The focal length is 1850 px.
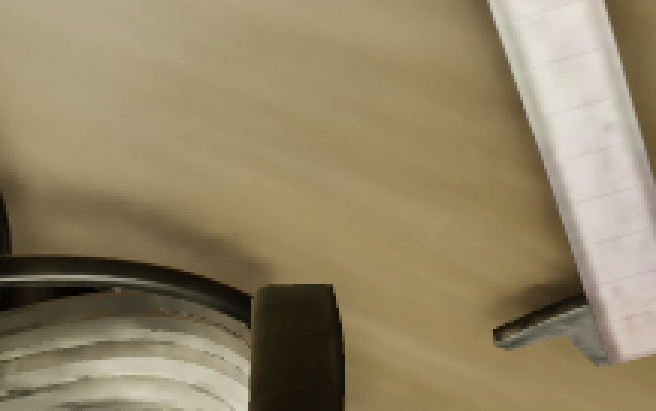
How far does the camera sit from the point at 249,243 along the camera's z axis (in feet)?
0.995

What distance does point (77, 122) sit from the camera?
11.08 inches

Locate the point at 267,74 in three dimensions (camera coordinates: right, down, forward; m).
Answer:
(-0.009, -0.020, 0.278)

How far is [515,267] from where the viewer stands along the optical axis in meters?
0.313

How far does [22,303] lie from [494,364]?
0.084 metres

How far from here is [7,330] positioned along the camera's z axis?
294 mm

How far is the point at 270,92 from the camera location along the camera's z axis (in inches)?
11.04

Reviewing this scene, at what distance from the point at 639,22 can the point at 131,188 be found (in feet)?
0.272

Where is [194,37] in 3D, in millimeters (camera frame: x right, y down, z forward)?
(-20, -25, 272)

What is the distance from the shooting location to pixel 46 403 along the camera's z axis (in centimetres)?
29.3

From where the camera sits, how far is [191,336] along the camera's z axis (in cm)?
29.8

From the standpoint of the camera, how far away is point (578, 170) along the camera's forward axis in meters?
0.287

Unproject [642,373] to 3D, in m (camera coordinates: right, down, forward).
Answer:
(0.057, 0.030, 0.335)

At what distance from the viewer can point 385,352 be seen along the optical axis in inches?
12.80
